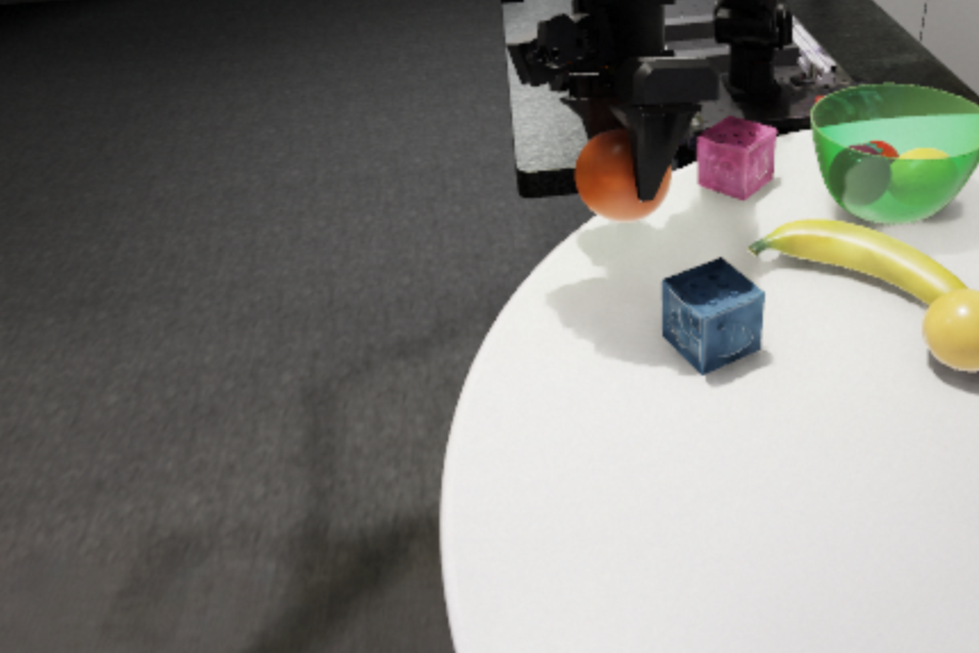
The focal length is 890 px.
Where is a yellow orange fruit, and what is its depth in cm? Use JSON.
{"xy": [973, 315], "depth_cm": 59.8}
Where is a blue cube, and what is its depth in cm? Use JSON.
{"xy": [716, 303], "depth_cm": 62.5}
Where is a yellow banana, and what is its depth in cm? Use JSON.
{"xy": [882, 255], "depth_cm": 70.0}
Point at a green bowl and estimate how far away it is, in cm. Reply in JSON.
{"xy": [907, 196], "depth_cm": 73.5}
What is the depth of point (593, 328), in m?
0.692
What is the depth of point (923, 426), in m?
0.589
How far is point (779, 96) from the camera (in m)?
1.145
